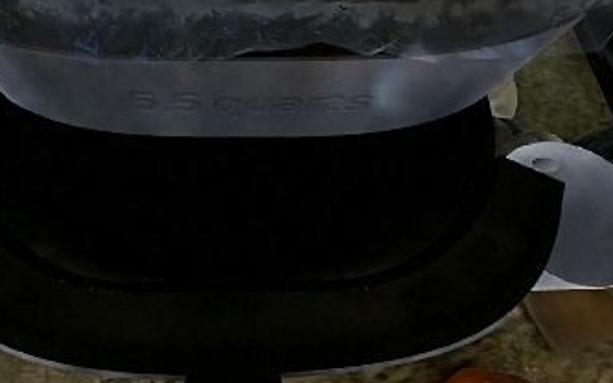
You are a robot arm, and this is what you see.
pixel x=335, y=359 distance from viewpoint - 13.1 cm
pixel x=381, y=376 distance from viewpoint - 32.3 cm
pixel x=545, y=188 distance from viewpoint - 17.2 cm
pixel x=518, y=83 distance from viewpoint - 45.0 cm
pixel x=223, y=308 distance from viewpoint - 12.7 cm
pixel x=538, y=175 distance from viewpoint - 17.5 cm
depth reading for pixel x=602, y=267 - 28.0 cm
